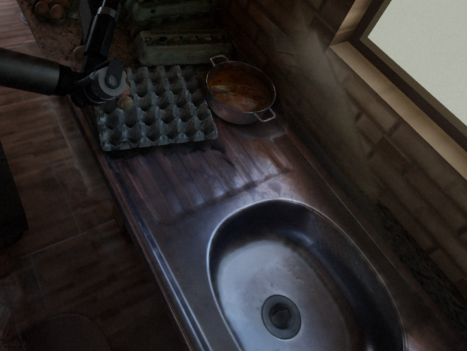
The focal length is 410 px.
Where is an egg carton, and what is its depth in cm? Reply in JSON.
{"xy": [186, 45], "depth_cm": 121.2}
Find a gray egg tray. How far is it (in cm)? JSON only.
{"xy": [183, 110], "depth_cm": 110.5}
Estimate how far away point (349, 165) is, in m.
1.045
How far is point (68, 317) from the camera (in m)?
1.615
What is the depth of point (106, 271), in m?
1.766
